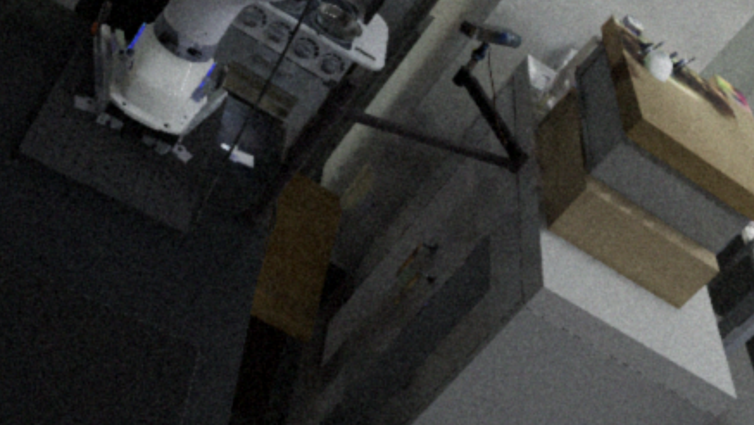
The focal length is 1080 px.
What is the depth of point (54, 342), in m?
1.41
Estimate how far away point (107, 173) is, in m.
1.82
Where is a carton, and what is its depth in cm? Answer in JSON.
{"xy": [587, 218], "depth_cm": 202.4}
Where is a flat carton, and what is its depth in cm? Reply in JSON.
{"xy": [704, 125], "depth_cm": 213.9}
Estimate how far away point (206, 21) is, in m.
1.90
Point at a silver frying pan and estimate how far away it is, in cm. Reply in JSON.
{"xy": [349, 28], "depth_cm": 263.3}
